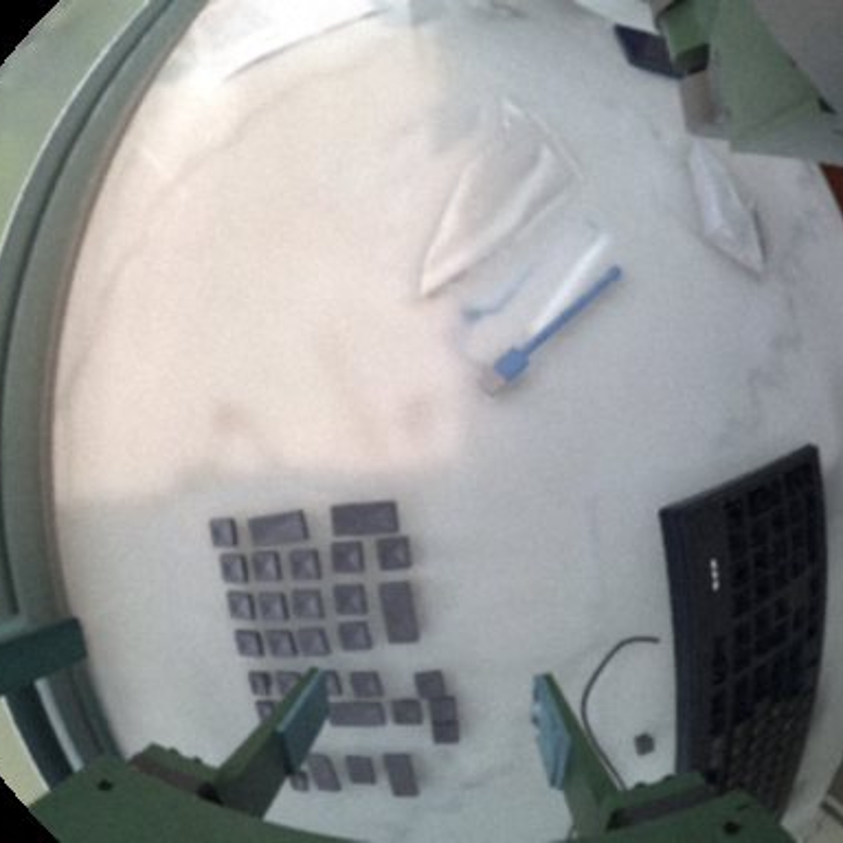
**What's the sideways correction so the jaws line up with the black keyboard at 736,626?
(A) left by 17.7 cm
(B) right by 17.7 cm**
B

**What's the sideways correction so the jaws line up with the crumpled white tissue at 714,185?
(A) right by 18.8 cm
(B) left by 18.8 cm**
A

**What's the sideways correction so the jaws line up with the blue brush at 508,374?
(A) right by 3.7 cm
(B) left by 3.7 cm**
A

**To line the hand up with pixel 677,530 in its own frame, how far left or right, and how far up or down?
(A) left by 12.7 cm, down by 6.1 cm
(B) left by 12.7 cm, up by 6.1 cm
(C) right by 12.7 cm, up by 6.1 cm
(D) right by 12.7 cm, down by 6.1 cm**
C

